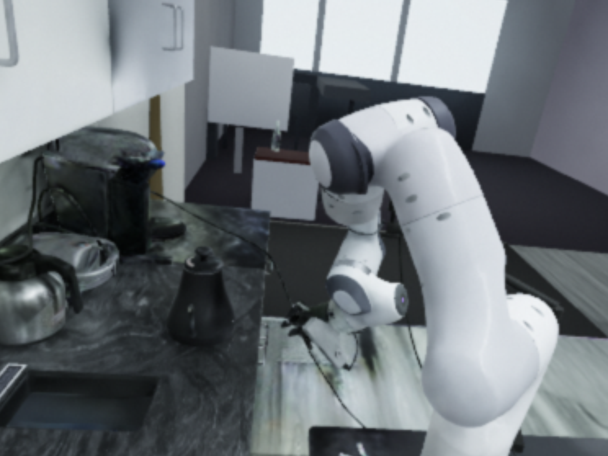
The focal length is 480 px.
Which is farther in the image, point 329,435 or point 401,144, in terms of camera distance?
point 329,435

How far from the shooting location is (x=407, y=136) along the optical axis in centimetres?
59.8

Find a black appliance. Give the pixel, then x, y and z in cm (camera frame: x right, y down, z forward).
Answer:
(118, 154), at (-48.8, -19.2, 132.6)

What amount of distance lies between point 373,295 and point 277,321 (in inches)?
72.95

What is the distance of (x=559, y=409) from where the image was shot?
2256 mm

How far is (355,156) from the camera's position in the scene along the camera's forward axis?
63.1cm

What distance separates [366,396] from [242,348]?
1.37 meters

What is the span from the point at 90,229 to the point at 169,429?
0.75m

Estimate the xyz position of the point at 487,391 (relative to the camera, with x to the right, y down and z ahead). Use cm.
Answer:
(19.4, 17.2, 49.2)

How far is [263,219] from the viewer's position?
1.80 m

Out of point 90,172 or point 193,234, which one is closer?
point 90,172

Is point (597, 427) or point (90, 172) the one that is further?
point (597, 427)

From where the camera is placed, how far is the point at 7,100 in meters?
0.55

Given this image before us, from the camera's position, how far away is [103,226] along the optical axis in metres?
1.37

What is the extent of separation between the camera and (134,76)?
1012 mm

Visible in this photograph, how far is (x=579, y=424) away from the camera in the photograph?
2168mm

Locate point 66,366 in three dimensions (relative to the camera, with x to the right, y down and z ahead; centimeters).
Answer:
(-44.7, 26.4, 92.6)

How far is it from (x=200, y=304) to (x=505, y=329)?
0.65m

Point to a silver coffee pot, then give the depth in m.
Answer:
(40, 291), 0.957 m

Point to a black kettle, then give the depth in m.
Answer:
[210,326], 1.014 m
